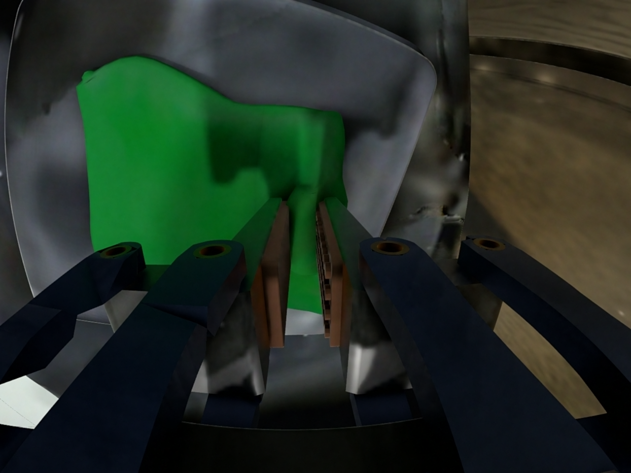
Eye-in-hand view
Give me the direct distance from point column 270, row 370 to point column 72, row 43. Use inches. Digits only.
10.6
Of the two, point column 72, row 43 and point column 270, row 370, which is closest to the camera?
point column 72, row 43
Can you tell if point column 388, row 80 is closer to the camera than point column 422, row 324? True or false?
false
